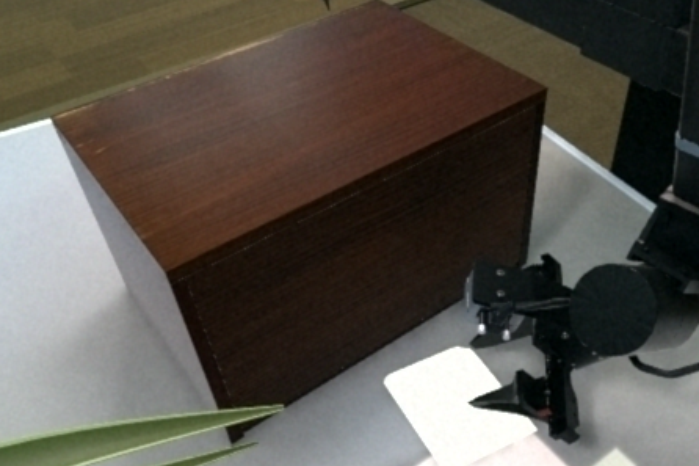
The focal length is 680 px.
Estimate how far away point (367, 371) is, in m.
0.644
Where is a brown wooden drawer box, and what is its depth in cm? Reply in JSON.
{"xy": [317, 261], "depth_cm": 52.8}
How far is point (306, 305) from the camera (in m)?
0.550
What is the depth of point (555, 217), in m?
0.786
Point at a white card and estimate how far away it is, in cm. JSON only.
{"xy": [463, 436], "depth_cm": 58.6}
